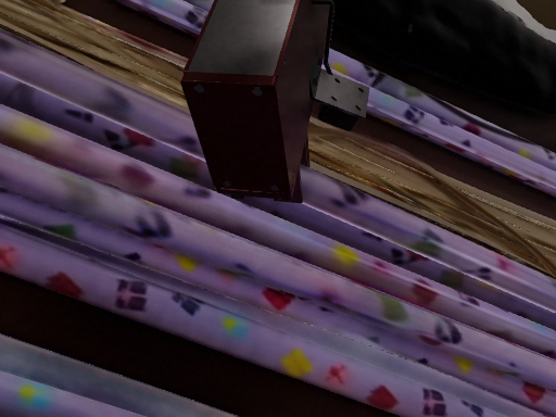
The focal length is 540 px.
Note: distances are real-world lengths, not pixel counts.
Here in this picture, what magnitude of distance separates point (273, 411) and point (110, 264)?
16.9cm

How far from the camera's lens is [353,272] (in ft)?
1.505

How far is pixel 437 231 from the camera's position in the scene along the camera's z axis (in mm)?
433

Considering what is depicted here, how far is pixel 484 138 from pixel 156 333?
0.457m

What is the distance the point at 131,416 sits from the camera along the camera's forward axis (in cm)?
35.9

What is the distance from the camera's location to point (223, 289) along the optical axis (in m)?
0.428

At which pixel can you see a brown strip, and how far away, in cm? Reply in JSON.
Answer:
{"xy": [325, 171], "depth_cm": 54.0}

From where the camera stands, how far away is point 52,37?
0.499m

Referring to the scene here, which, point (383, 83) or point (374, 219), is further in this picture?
point (383, 83)

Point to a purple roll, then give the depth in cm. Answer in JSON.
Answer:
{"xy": [315, 189], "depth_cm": 40.4}

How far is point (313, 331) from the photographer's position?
44.8cm

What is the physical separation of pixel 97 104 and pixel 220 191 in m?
0.125

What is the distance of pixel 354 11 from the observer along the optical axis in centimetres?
61.6

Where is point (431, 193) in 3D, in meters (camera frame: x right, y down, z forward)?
(0.167, -0.016, 0.592)

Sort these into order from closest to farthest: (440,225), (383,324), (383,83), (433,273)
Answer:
(383,324)
(433,273)
(440,225)
(383,83)

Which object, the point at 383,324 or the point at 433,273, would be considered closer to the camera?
the point at 383,324

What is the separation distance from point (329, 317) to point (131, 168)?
0.198m

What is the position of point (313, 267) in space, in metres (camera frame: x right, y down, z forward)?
(0.028, 0.048, 0.437)

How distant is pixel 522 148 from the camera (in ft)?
2.192
